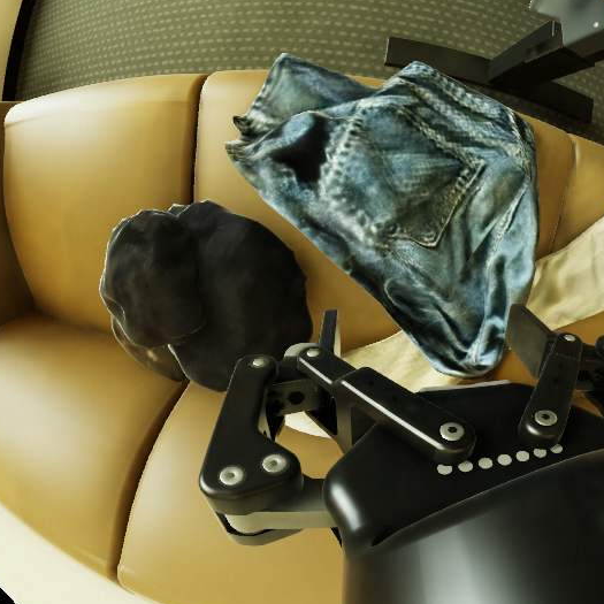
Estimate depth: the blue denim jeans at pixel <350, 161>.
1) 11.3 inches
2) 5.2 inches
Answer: 1
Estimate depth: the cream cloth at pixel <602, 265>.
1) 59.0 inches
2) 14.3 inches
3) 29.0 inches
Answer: 2
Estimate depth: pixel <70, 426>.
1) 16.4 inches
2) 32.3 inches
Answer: 1
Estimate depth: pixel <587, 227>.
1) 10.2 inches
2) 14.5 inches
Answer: 2
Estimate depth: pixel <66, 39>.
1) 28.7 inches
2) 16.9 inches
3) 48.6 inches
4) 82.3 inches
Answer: 1
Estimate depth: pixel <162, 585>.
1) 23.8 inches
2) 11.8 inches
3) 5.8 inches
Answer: 2
